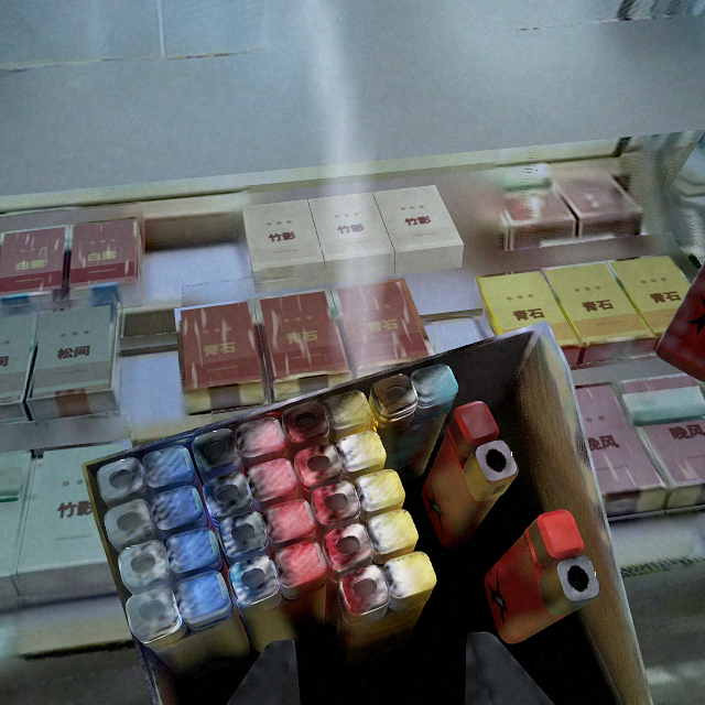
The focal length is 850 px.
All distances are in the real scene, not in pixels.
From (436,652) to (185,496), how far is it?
0.10 m

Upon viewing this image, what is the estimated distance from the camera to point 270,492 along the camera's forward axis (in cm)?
20.8

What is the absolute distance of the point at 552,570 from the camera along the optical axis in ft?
0.67

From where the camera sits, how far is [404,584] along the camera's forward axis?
0.20 metres

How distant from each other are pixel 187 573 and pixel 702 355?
0.21 meters

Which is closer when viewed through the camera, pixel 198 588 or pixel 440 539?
pixel 198 588

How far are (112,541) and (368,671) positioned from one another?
9.9 centimetres

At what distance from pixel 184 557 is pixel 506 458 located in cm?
8.3

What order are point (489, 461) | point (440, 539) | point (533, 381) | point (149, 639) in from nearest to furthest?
point (149, 639), point (489, 461), point (533, 381), point (440, 539)

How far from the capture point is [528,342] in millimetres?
240

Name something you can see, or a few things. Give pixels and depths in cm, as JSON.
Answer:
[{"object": "blue lighter", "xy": [197, 616], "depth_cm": 19.5}]

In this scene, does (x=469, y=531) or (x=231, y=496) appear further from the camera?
(x=469, y=531)

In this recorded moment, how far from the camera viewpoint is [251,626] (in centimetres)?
22.3

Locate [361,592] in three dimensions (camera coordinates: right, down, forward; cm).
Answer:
(0.2, 5.7, 20.2)

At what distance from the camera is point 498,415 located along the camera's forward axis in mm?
291

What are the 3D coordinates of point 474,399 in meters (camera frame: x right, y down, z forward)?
(0.039, 0.015, 0.269)

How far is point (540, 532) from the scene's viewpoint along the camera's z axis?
209mm

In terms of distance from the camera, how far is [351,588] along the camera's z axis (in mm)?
198
